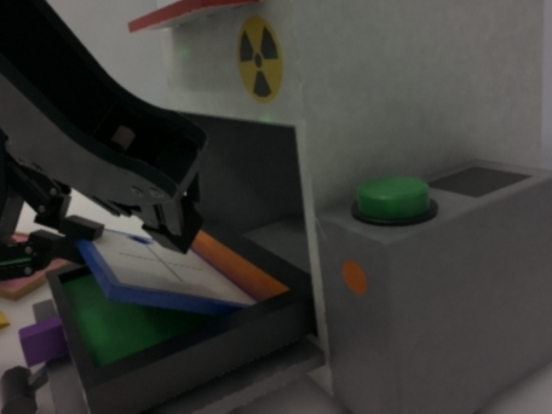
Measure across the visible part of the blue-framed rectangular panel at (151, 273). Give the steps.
True size: about 8.5 cm
Edges: (83, 258), (256, 297)
Size in the image = sqrt((256 - 83)^2 + (297 - 258)^2) = 177 px
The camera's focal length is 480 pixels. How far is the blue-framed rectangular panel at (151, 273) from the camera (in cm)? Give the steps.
Depth = focal length * true size / size in the image = 480 * 8.5 / 177 = 23.1 cm
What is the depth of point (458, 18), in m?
0.207
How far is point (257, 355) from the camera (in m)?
0.202
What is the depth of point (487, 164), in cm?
21.6
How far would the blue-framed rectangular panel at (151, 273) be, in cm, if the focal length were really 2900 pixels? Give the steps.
Depth = focal length * true size / size in the image = 2900 * 8.5 / 177 = 139.3 cm
